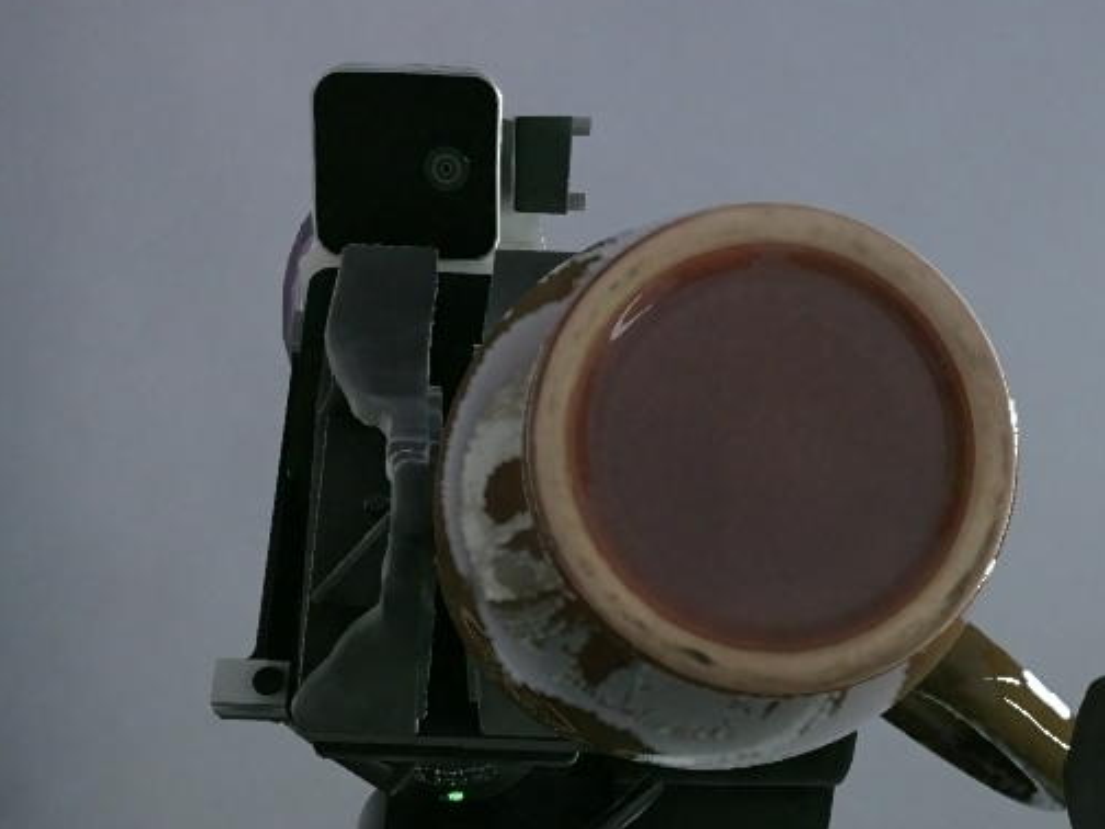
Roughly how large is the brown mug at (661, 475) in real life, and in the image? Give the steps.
True size ≈ 5.6 cm
Edge pixels: (438, 449), (1010, 518)
Size in the image = sqrt((1010 - 438)^2 + (518 - 449)^2) = 576 px
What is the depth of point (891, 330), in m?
0.117
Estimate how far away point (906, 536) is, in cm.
11.5
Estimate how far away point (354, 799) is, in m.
0.740
